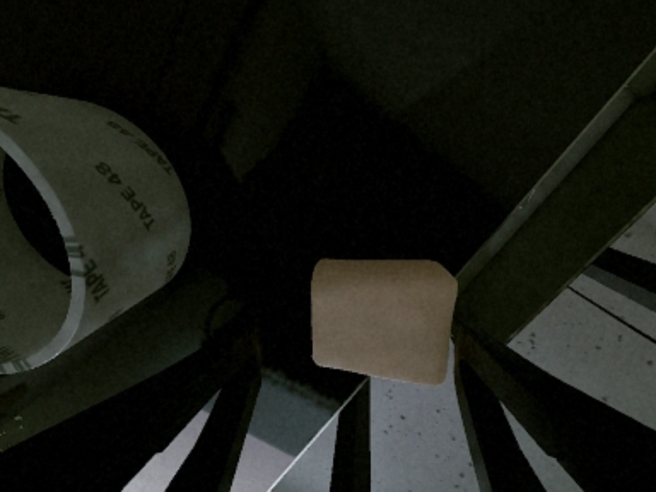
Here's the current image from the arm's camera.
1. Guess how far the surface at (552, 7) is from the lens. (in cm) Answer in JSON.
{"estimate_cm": 8.0}
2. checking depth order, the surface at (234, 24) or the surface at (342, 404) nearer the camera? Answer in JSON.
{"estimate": "surface at (234, 24)"}
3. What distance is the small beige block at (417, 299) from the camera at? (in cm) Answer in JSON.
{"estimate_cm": 9.2}
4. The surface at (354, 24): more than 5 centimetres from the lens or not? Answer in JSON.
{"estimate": true}
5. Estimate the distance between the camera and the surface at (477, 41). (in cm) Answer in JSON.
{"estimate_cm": 8.6}
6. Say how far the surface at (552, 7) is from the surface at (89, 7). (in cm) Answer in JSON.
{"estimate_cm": 15.1}
